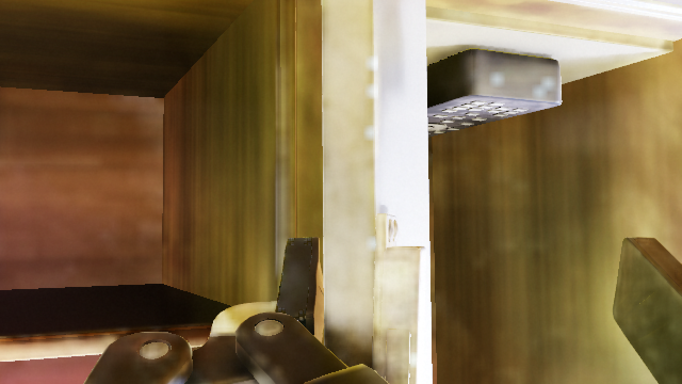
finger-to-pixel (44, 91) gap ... 14.2 in
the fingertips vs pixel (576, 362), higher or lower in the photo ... higher
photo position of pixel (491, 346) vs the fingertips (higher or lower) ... lower
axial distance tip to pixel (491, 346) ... 10.2 in
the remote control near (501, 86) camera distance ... 13.2 in
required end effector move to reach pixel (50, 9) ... left: 5.9 in; up: 1.7 in; forward: 5.8 in
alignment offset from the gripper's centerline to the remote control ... right: 1.8 in; up: 0.2 in
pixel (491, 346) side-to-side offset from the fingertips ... right: 2.9 in
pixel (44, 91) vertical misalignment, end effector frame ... down: 0.9 in
